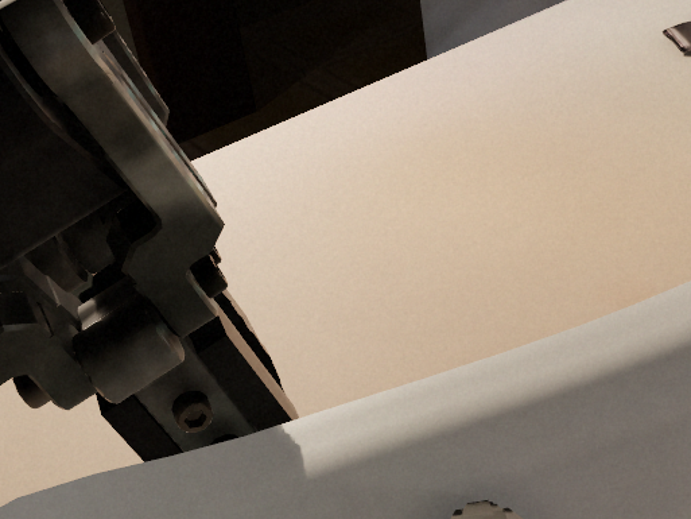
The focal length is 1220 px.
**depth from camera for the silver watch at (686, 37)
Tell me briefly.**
Close to 0.392 m.

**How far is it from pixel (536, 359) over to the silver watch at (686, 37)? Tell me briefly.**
Roughly 0.276 m.

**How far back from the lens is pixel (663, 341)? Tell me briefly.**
0.143 m or so.

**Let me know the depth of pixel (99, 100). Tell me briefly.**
Roughly 0.121 m.

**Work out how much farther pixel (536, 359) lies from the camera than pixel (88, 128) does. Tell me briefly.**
It's 0.021 m deeper.

